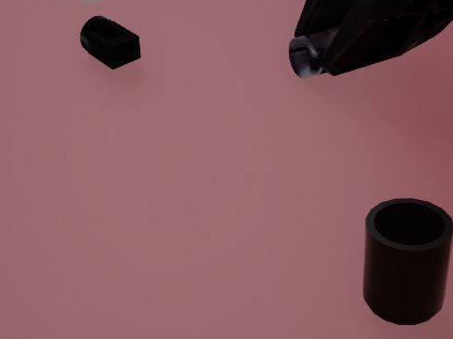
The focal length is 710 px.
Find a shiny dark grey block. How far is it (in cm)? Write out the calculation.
Location: (303, 52)
Endpoints: (311, 34), (322, 73)
Size in the image = √((322 − 311)² + (73 − 34)²) = 41 px
Real size ≈ 1.2 cm
Distance from the camera = focal length × real size ÷ size in the image = 710 × 1.2 ÷ 41 = 20.8 cm
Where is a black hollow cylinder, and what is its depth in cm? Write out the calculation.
Location: (396, 279)
Endpoints: (404, 324), (411, 198)
Size in the image = √((411 − 404)² + (324 − 198)²) = 126 px
Real size ≈ 2.3 cm
Distance from the camera = focal length × real size ÷ size in the image = 710 × 2.3 ÷ 126 = 13.0 cm
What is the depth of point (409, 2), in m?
0.178
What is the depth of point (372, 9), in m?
0.180
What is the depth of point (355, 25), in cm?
18.4
